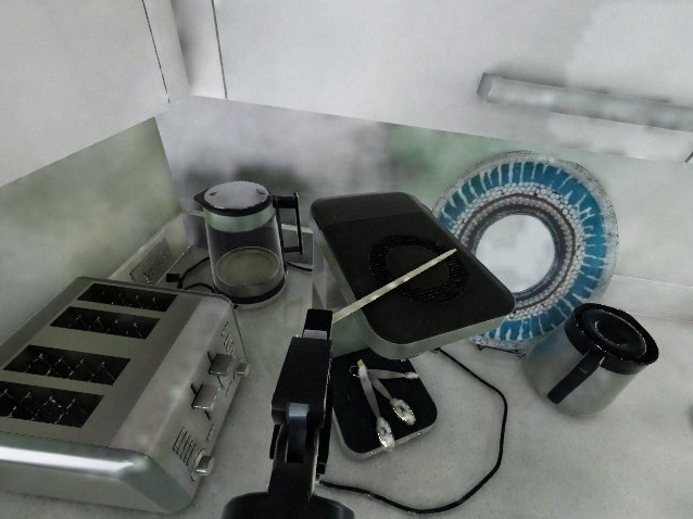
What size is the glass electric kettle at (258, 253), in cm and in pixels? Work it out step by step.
Real size ≈ 26.5 cm
Endpoints: (242, 181), (269, 298)
Apparent size = √((269 - 242)² + (298 - 181)²) = 120 px
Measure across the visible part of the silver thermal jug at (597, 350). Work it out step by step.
Real size ≈ 22.7 cm
Endpoints: (547, 399), (632, 317)
Apparent size = √((632 - 547)² + (399 - 317)²) = 118 px
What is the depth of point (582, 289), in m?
0.687
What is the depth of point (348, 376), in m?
0.572
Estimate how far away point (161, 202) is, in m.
0.729
